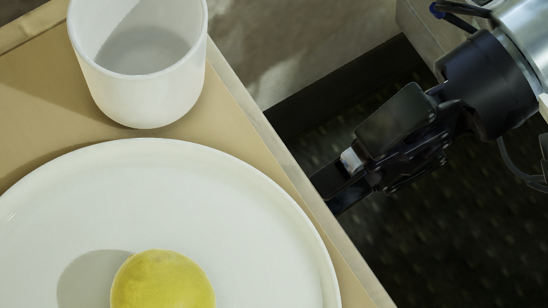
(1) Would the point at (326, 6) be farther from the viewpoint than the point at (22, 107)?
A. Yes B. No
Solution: A.
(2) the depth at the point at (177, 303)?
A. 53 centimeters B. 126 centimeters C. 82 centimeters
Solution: B.
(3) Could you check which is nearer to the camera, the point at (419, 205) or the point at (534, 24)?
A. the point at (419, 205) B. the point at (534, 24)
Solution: B.
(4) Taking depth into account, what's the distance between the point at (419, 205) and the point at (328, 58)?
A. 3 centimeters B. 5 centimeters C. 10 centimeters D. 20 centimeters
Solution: D.
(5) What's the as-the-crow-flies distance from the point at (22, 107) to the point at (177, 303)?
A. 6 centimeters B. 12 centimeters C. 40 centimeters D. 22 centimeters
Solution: D.
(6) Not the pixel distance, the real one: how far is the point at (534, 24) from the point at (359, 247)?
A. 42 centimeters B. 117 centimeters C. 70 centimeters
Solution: C.
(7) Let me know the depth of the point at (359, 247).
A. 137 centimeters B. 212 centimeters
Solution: B.
